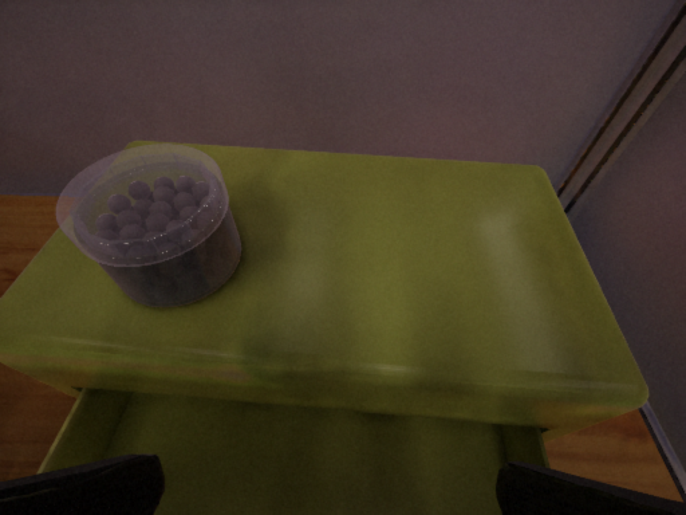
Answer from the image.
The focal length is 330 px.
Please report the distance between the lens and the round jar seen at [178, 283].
The round jar seen at [178, 283] sits about 135 millimeters away.
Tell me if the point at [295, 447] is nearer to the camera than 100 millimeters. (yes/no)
no
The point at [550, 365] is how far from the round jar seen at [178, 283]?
Approximately 153 millimeters.
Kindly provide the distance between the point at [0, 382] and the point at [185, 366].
Straight line: 316 millimeters.
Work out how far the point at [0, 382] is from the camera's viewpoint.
I'd estimate 311 millimeters.
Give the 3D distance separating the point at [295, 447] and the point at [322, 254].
About 124 millimeters apart.
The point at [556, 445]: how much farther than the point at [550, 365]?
About 153 millimeters.
